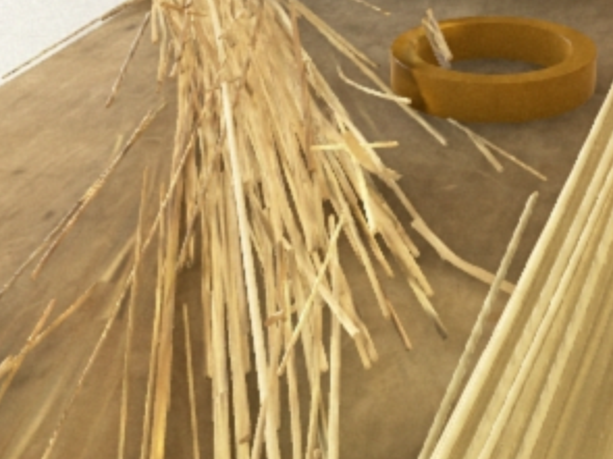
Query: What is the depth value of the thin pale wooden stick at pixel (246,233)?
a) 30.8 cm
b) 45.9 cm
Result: b)
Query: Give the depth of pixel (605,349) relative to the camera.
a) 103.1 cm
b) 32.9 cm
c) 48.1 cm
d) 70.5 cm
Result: b)
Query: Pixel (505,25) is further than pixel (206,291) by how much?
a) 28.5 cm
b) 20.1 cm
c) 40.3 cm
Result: b)
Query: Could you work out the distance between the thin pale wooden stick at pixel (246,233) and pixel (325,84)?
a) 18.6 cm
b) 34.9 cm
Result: a)
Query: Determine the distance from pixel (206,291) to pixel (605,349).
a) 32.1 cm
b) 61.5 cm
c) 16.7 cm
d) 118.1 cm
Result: c)
